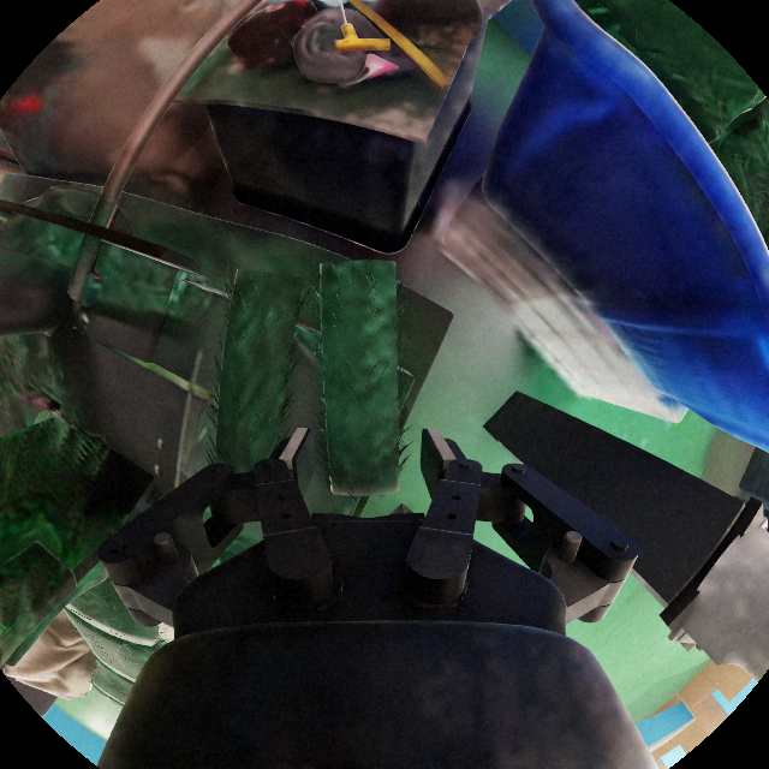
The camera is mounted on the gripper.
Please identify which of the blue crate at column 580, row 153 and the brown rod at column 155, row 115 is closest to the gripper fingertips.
The brown rod
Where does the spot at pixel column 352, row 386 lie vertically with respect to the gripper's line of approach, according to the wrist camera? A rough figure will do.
Up 2 centimeters
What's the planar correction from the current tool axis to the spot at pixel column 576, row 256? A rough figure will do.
Right 28 centimeters, up 15 centimeters
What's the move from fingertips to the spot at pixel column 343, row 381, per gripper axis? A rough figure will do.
Left 1 centimeter, up 2 centimeters, forward 4 centimeters
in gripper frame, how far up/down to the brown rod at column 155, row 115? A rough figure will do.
Up 21 centimeters
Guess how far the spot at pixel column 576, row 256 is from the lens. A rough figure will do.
Approximately 37 centimeters
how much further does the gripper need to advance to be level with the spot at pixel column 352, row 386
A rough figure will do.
Approximately 4 centimeters
